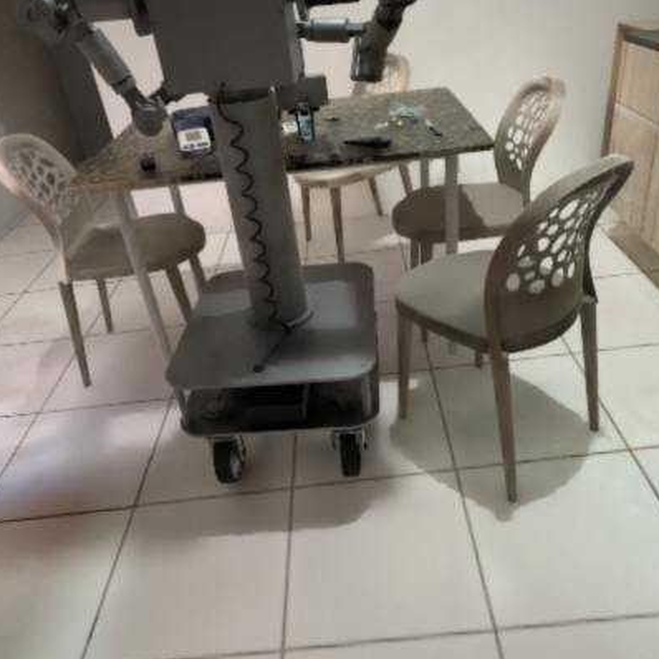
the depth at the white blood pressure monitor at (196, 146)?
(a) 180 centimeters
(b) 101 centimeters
(a) 180 centimeters
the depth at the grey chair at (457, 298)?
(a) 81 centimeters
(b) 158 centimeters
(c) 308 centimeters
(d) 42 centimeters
(b) 158 centimeters
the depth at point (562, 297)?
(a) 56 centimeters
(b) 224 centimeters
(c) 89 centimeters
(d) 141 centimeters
(d) 141 centimeters
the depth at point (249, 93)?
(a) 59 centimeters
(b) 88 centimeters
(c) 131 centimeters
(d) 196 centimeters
(c) 131 centimeters
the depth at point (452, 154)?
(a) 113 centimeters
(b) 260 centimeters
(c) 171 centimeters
(c) 171 centimeters
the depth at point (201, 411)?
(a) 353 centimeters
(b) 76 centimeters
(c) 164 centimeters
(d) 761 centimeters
(c) 164 centimeters
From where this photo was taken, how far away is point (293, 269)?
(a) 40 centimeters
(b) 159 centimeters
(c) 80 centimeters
(b) 159 centimeters
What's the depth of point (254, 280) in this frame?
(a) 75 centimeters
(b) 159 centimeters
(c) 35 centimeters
(b) 159 centimeters
